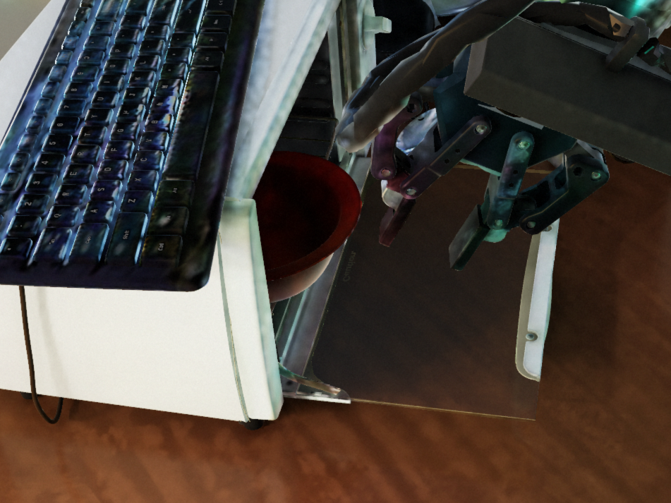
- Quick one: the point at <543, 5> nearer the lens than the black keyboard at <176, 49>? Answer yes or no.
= Yes
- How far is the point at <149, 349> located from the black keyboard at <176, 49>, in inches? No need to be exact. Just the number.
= 8
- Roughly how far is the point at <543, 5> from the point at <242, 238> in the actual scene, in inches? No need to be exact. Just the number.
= 9
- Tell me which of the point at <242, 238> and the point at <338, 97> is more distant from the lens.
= point at <338, 97>
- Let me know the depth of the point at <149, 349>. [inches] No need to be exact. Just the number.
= 27
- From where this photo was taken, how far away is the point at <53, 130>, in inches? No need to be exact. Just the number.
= 26
